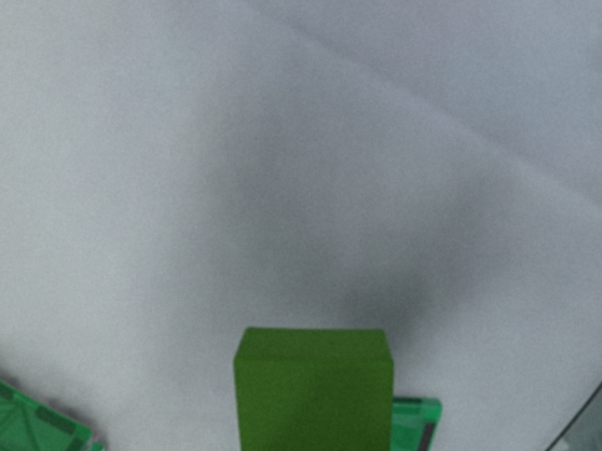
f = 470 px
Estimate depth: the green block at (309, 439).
87 mm
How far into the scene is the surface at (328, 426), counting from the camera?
86 mm
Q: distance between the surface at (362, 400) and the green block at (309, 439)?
14 mm
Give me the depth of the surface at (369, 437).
86 mm
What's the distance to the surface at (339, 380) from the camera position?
84 mm
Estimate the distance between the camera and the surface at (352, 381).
84 mm
